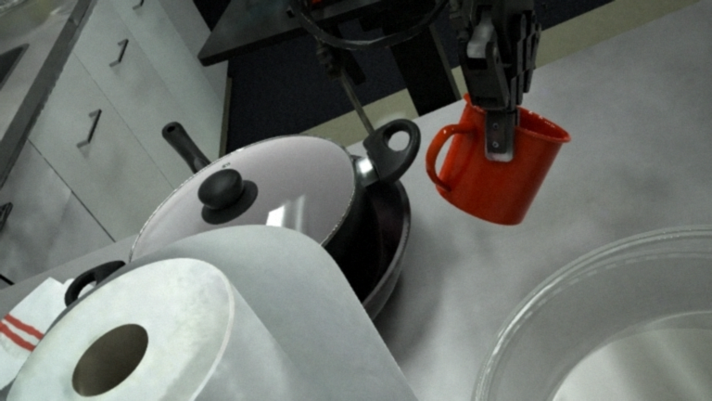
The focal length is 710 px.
What's the camera's distance to point (382, 42)? (Unit: inches) A rough figure will do. Return JSON.
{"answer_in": 16}
Can you tell how far the red mug @ (486, 188) is from the camera? (Unit: inches) A rough figure will do. Return JSON.
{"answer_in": 22}
Work out which of point (311, 290) and the clear plastic round container @ (502, 359) is closer to the camera. Return JSON.
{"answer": "point (311, 290)"}
Is point (696, 12) farther from the camera than point (257, 261)? Return JSON.
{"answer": true}
Distance from camera to point (320, 288): does it exceed 10 in? Return JSON.
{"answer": true}
What's the depth to point (97, 26)? (Unit: inches) A rough figure will do. Return JSON.
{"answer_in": 87}
What is the direct line distance between point (320, 288) and the red mug @ (486, 188)? (Unit: inches) A rough figure will do. Return JSON.
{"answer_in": 8}
How far is the clear plastic round container @ (502, 359) away from point (97, 26)? (Unit: inches) A rough figure will do. Return JSON.
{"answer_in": 80}
